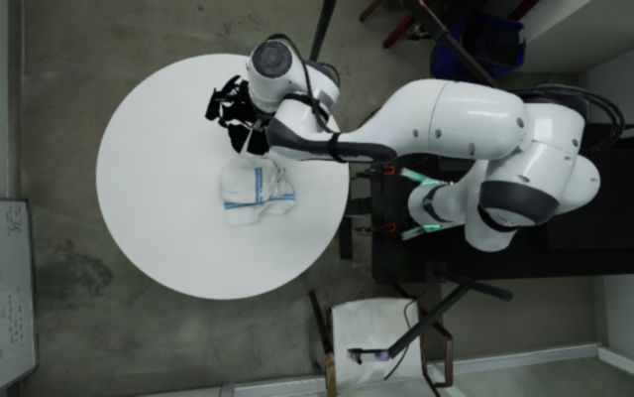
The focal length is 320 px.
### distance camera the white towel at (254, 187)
1.16 metres.

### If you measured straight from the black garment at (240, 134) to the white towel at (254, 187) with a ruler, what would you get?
0.25 metres.

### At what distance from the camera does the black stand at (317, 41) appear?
0.84 metres.

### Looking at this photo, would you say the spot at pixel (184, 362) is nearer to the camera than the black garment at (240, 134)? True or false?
False.

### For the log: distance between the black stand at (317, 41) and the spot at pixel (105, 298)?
1.74 metres.

